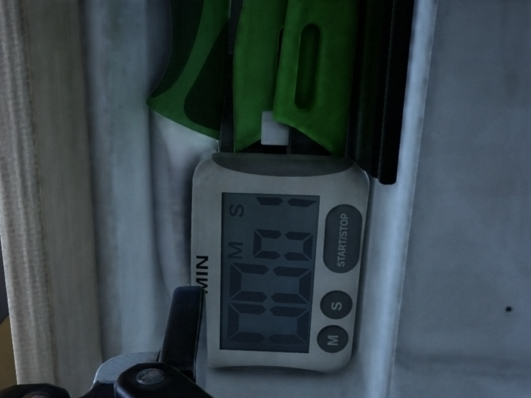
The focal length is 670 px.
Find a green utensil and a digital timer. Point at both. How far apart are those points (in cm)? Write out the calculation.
Green utensil: pixel (299, 95), depth ~ 22.6 cm
Digital timer: pixel (309, 240), depth ~ 23.8 cm
Gap in the image plane ~ 5.0 cm
Depth gap = 23.8 - 22.6 = 1.2 cm
Straight-line distance = sqrt(gap in the image plane**2 + depth gap**2) = sqrt(5.0**2 + 1.2**2) = 5.1 cm
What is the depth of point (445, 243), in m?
0.25
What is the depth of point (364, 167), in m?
0.22
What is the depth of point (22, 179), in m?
0.17
